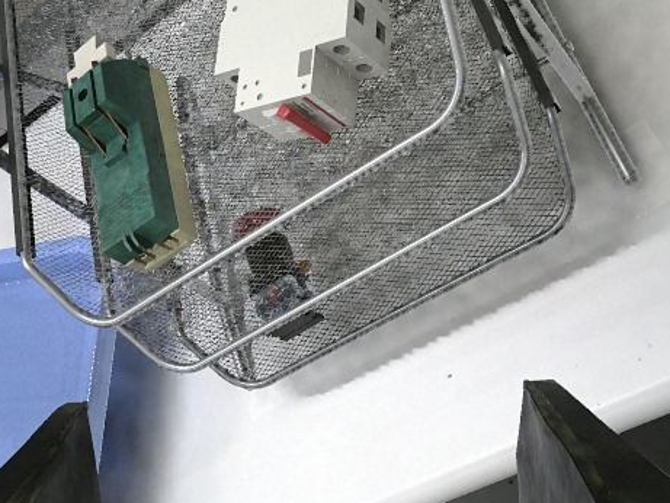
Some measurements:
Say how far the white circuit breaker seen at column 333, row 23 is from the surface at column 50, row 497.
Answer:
30.3 cm
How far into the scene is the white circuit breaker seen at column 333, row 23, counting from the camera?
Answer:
37.5 cm
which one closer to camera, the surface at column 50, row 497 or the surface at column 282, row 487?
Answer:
The surface at column 50, row 497
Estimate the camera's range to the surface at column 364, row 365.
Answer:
54.8 cm
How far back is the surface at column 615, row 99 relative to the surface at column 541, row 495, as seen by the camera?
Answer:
39.1 cm
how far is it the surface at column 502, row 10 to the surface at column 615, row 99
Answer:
9.0 cm
